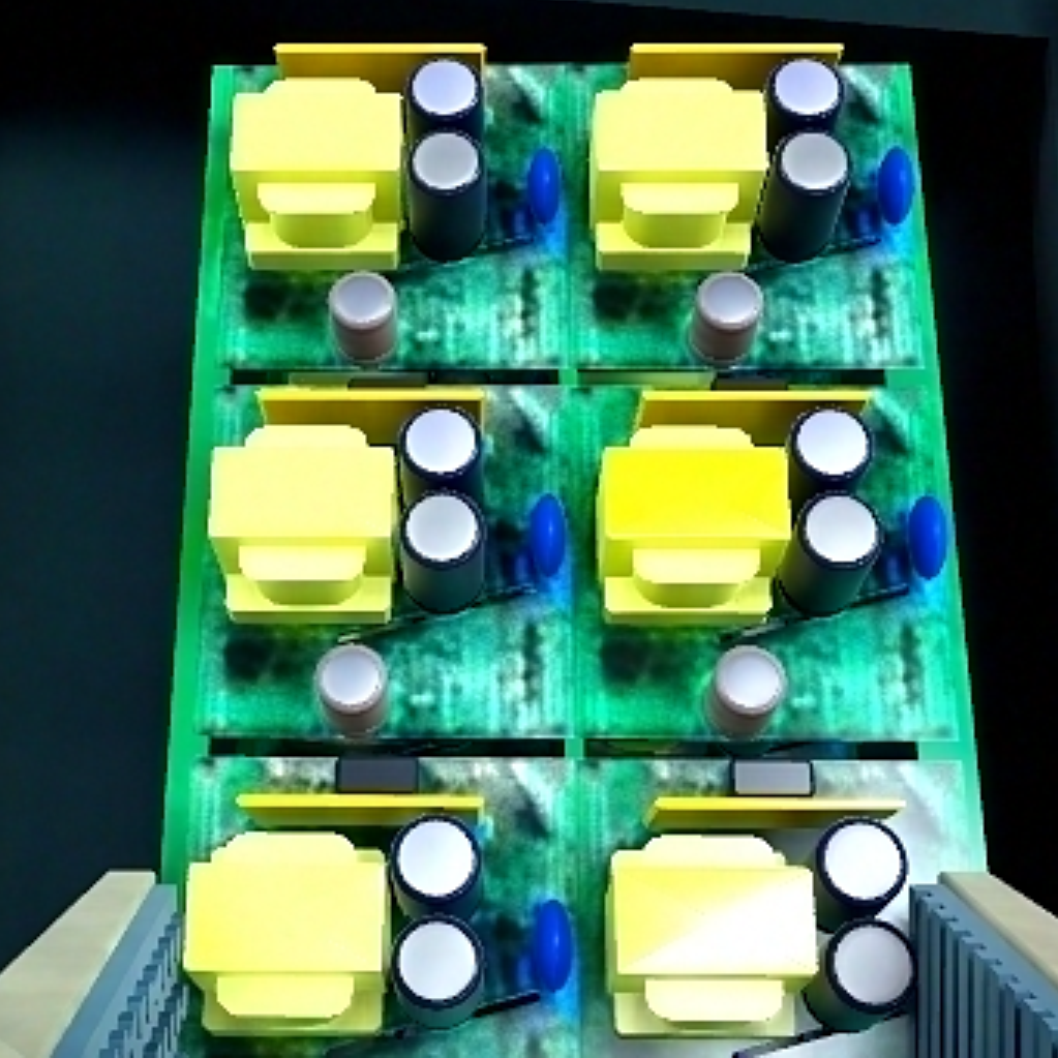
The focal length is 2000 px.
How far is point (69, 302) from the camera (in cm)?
27.4
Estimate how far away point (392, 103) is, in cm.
20.2
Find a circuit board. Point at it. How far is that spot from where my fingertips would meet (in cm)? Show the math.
Where the fingertips would meet: pixel (543, 971), depth ≈ 17.9 cm
Circuit board: pixel (650, 513), depth ≈ 18.4 cm
Forward = object depth - fingertip depth = 18.4 - 17.9 = 0.5 cm
Right of the fingertips ≈ 1.0 cm
Down from the fingertips ≈ -4.1 cm
Total distance = √(forward² + right² + down²) = √(0.5² + 1.0² + (-4.1)²) = 4.2 cm
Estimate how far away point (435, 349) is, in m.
0.208
